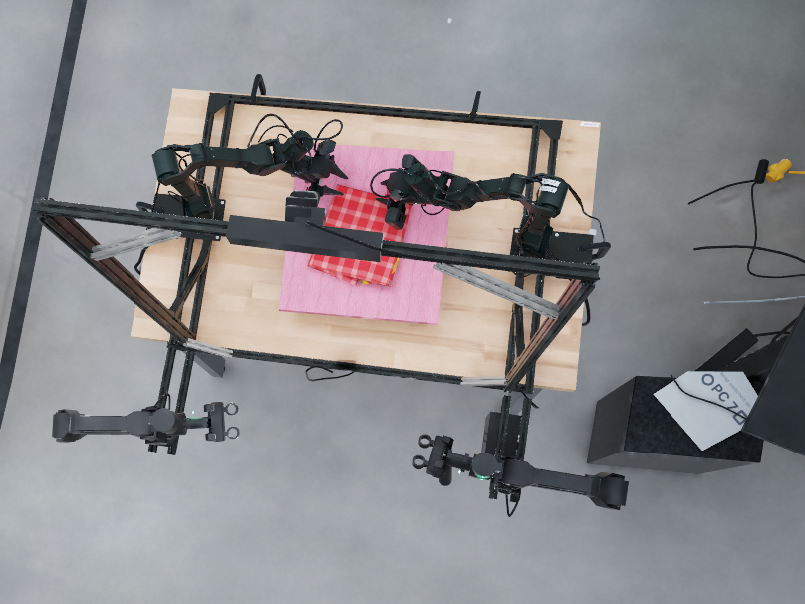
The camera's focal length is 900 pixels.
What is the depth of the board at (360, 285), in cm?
237.9
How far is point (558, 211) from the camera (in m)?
2.018
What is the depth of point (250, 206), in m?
2.549
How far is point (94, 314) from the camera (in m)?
3.493
